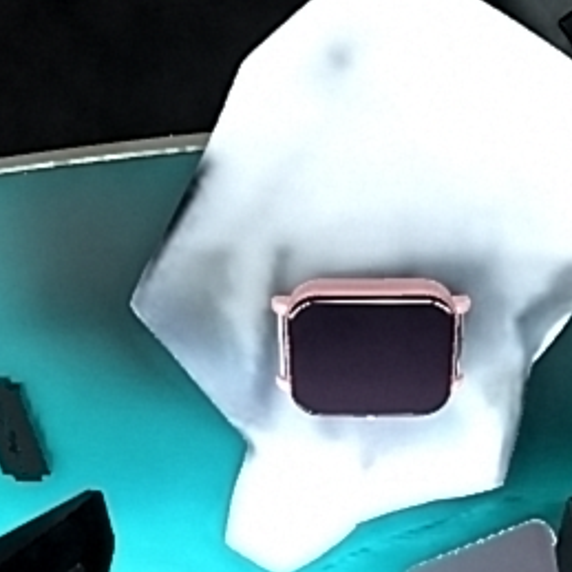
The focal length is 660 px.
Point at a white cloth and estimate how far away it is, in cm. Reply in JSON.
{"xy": [414, 153], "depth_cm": 16.7}
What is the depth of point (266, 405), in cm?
19.8
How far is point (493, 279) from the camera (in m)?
0.18
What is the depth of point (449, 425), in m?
0.20
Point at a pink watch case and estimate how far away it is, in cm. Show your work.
Pixel: (411, 363)
Endpoints: (280, 351), (461, 346)
Span in the image = √((461 - 280)² + (351 - 346)²) = 181 px
True span ≈ 4.9 cm
Distance = focal length · true span / span in the image = 660 · 4.9 / 181 = 17.9 cm
